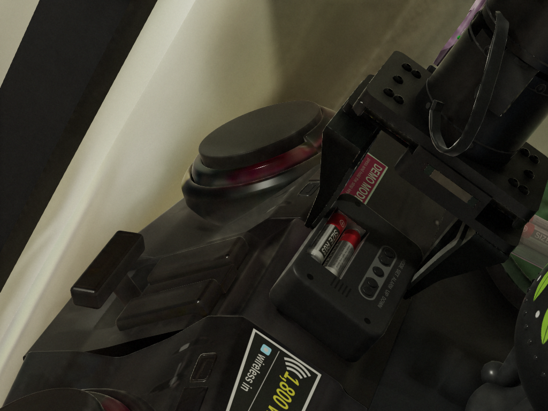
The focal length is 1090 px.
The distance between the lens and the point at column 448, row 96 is 519 millimetres.
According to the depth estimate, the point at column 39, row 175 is 806 millimetres from the camera.
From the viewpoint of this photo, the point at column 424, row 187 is 531 millimetres away.
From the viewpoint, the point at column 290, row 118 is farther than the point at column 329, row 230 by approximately 150 millimetres.
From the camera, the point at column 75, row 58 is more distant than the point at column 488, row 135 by 224 millimetres.
